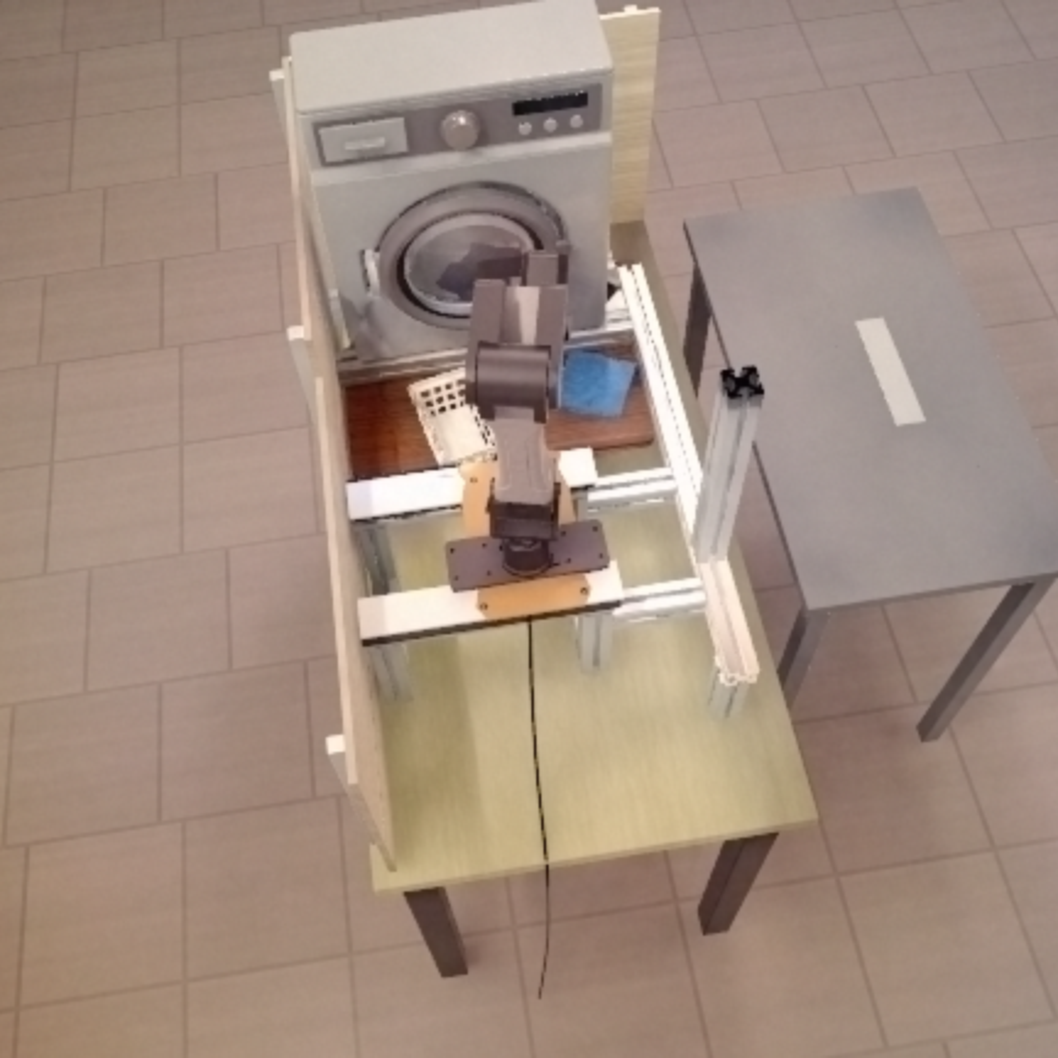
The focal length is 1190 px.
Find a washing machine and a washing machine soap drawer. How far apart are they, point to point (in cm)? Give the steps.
Washing machine: pixel (456, 60), depth ~ 140.6 cm
Washing machine soap drawer: pixel (353, 138), depth ~ 141.1 cm
Difference across the image ~ 15.3 cm
Depth difference = 141.1 - 140.6 = 0.5 cm
Distance = sqrt(difference across the image**2 + depth difference**2) = sqrt(15.3**2 + 0.5**2) = 15.3 cm
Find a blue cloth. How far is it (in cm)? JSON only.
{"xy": [593, 378], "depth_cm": 174.7}
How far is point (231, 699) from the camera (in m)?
2.456
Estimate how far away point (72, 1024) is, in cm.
213.9
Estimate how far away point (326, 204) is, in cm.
147.8
